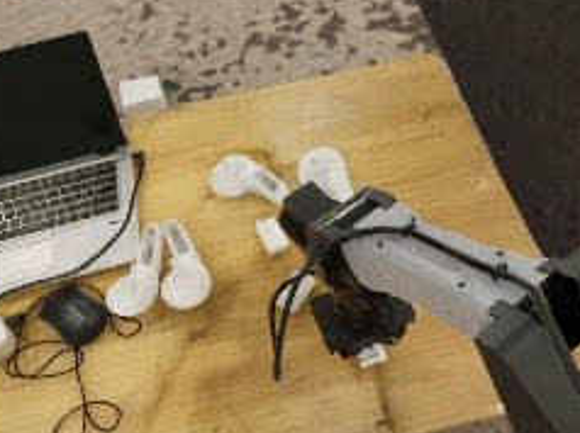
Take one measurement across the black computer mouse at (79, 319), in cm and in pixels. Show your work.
Actual span: about 8.7 cm
Edges: (55, 294), (98, 338)
Span in pixels = sqrt((98 - 55)^2 + (338 - 294)^2) = 62 px
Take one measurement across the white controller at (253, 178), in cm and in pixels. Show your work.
Actual span: about 11.1 cm
Edges: (212, 173), (282, 182)
Span in pixels = sqrt((282 - 212)^2 + (182 - 173)^2) = 71 px
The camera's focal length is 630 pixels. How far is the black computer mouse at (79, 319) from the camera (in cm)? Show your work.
Distance from the camera = focal length * actual span / span in pixels = 630 * 8.7 / 62 = 88.4 cm
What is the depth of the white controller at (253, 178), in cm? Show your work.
Distance from the camera = focal length * actual span / span in pixels = 630 * 11.1 / 71 = 98.5 cm
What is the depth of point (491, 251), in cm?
41.0
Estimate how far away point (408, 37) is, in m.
1.41
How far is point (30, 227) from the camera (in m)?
0.95
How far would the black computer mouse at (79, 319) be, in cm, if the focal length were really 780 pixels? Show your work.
Distance from the camera = focal length * actual span / span in pixels = 780 * 8.7 / 62 = 109.5 cm
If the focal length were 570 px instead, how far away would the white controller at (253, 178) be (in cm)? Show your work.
Distance from the camera = focal length * actual span / span in pixels = 570 * 11.1 / 71 = 89.1 cm
